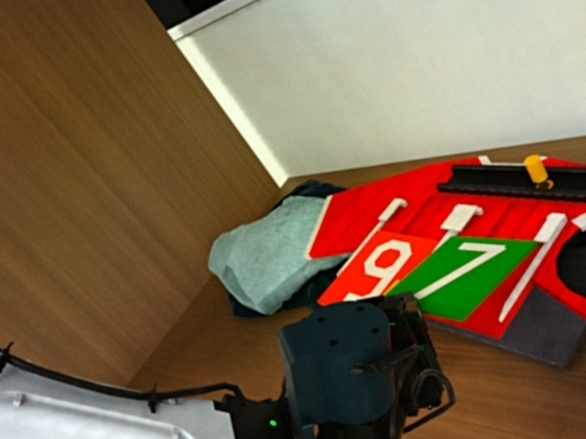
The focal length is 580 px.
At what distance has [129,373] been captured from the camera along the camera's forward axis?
103.5cm

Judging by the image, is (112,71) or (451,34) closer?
(451,34)

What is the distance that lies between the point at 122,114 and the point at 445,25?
58.2 cm

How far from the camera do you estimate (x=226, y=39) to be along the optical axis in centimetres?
110.0

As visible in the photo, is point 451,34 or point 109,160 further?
point 109,160

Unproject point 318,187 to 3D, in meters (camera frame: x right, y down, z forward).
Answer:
(0.048, -0.061, 1.097)

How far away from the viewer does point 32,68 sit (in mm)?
938

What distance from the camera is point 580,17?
73.3cm

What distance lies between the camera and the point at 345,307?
15.64 inches

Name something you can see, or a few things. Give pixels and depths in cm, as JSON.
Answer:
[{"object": "peg", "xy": [532, 160], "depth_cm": 61.6}, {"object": "green plate", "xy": [457, 281], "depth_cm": 54.8}]

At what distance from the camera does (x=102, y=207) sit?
1013 mm

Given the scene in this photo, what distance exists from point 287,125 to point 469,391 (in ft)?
2.318

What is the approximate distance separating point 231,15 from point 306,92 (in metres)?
0.198

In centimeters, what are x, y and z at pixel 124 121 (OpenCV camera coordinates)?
(-30.8, -17.9, 104.7)

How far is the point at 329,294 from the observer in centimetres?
69.5

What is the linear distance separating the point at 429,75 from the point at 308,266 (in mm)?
363

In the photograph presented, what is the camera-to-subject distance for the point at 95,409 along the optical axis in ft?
1.124

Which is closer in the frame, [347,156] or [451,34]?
[451,34]
